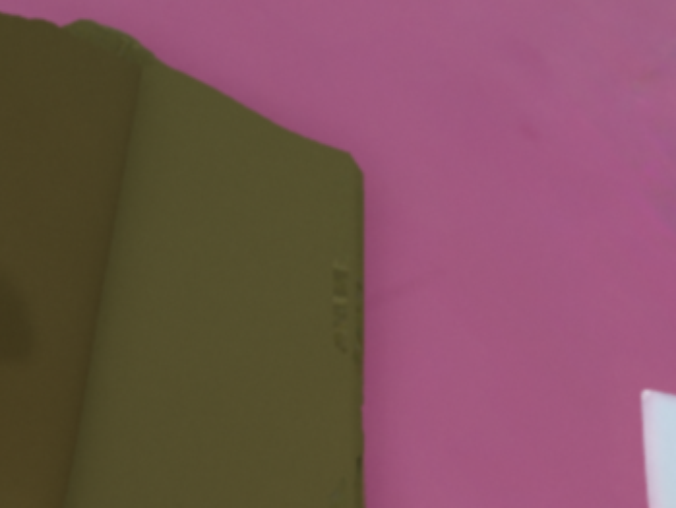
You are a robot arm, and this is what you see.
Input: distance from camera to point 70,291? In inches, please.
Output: 9.3
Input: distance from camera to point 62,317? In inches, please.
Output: 9.1
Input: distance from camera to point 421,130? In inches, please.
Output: 13.0
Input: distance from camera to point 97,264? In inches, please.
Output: 9.8
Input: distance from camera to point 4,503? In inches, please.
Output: 7.9
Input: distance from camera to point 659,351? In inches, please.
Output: 11.7
